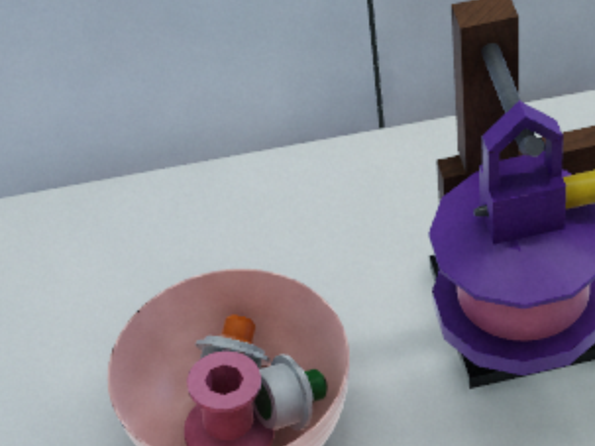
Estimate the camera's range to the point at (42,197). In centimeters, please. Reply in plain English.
The estimated depth of the point at (42,197) from the camera is 116.8 centimetres.
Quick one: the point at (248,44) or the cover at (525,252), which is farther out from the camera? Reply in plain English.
Between the cover at (525,252) and the point at (248,44), the greater distance from the camera belongs to the point at (248,44).
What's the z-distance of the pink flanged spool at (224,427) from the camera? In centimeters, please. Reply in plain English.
Relative to the camera, the pink flanged spool at (224,427) sits at a depth of 97.4 centimetres.
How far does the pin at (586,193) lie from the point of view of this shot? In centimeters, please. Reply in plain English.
The distance from the camera to the pin at (586,193) comes out to 86.2 centimetres.
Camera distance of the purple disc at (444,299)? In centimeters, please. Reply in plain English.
From the lens, the purple disc at (444,299) is about 92.5 centimetres away.
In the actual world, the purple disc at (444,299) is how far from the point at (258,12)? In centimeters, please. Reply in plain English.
A straight line from the purple disc at (444,299) to the point at (258,12) would be 27.1 centimetres long.
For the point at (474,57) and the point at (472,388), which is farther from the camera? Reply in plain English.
Looking at the point at (474,57) and the point at (472,388), the one further back is the point at (472,388).
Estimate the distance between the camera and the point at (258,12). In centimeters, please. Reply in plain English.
The point at (258,12) has a depth from the camera of 109.1 centimetres.
